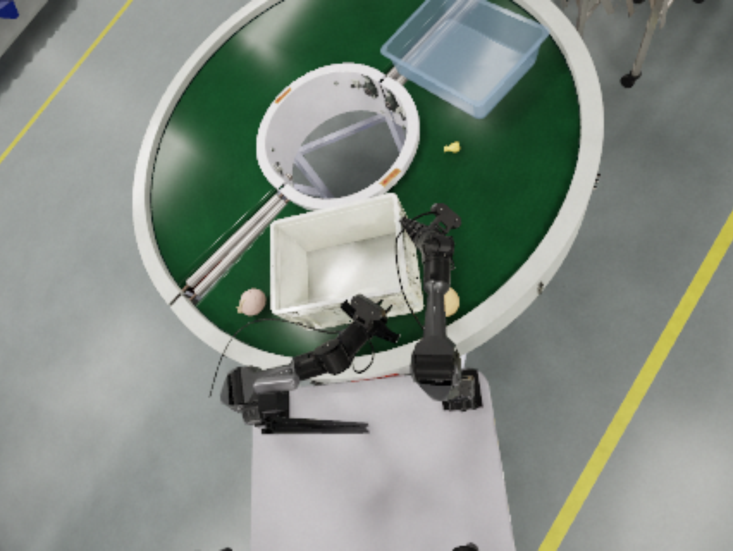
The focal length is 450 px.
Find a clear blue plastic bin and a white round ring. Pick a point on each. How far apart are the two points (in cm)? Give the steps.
Clear blue plastic bin: pixel (474, 61), depth: about 161.9 cm
White round ring: pixel (308, 100), depth: about 186.6 cm
Difference across the image: about 63.4 cm
Depth difference = 186.6 - 161.9 = 24.7 cm
Total distance = sqrt(difference across the image^2 + depth difference^2) = sqrt(63.4^2 + 24.7^2) = 68.0 cm
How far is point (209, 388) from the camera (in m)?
2.433
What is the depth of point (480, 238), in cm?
139.8
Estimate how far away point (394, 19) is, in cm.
180.0
